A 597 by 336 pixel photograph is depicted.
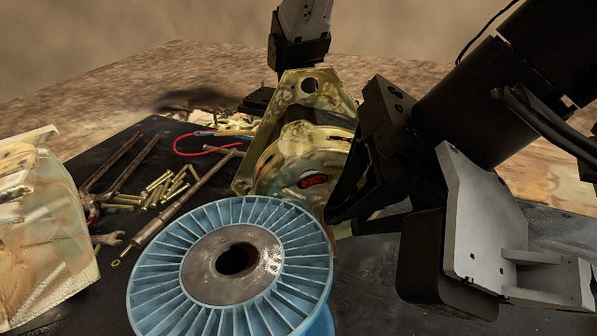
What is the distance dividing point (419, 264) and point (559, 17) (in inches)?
4.69

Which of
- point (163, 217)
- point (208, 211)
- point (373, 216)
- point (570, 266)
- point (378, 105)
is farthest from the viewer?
point (163, 217)

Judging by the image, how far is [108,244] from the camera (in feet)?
1.166

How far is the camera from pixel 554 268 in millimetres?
137

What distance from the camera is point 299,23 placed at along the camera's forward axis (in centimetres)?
42.5

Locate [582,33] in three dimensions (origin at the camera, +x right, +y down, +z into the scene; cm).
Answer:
(11.5, -5.5, 13.6)

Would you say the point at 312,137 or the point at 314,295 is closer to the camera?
the point at 314,295

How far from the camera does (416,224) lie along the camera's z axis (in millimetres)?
154

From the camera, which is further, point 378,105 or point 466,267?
point 378,105

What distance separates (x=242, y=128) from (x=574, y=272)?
0.927 metres

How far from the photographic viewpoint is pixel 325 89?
11.67 inches

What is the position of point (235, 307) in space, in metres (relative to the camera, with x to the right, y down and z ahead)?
(-0.034, 0.075, 0.181)

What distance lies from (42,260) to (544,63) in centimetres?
39.2

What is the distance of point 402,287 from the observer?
146 mm

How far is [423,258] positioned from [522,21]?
0.380 ft

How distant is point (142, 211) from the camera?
39.3 centimetres

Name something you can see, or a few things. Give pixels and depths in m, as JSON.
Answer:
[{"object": "small spanner", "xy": [111, 240], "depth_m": 0.355}]

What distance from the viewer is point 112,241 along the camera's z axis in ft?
1.162
